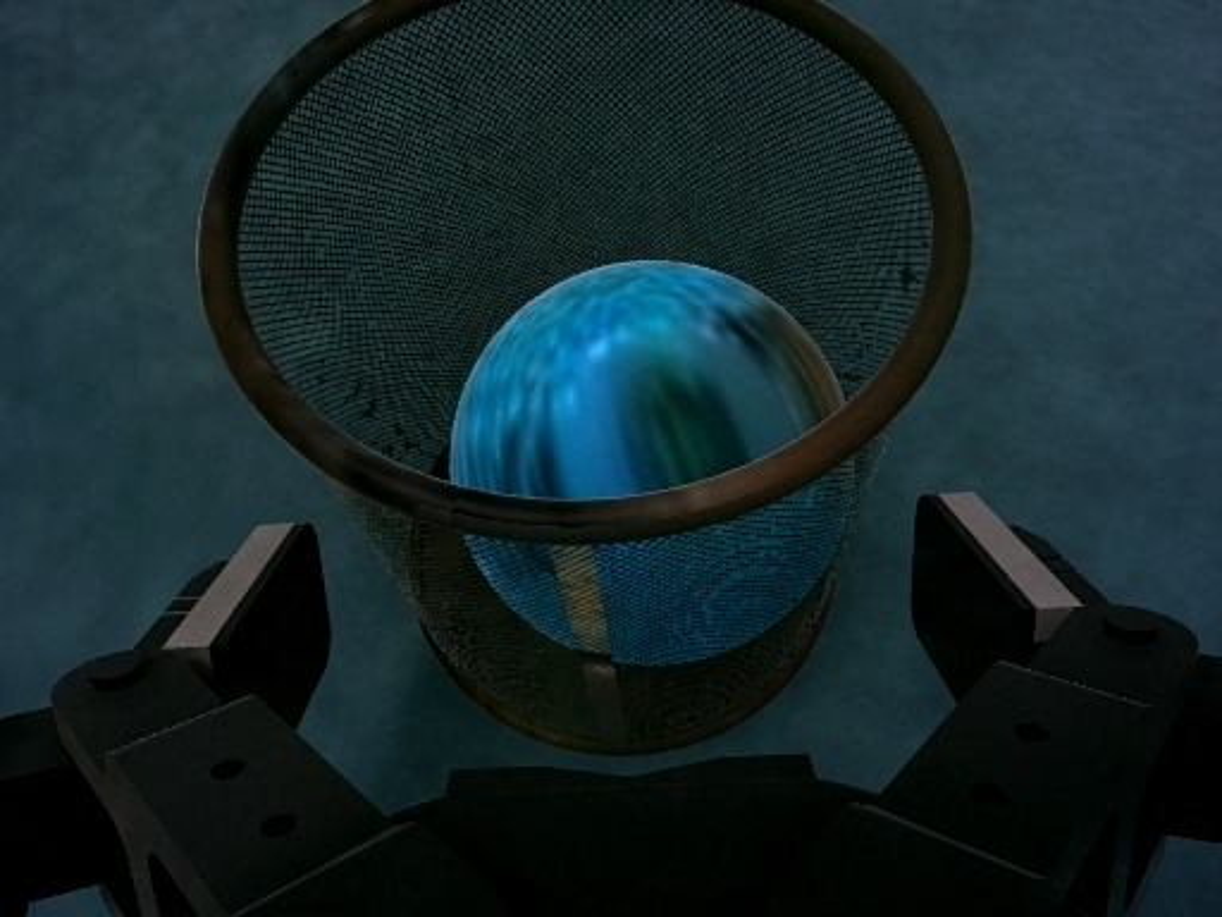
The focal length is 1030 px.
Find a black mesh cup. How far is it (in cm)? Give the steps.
Position in the image: (435, 509)
Edge pixels: (233, 378), (925, 378)
Apparent size = 925 − 233 = 692 px
Actual size ≈ 7.1 cm
Depth = focal length × actual size ÷ apparent size = 1030 × 7.1 ÷ 692 = 10.6 cm
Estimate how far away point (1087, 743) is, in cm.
7.7
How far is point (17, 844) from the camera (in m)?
0.098
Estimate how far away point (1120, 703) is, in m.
0.082
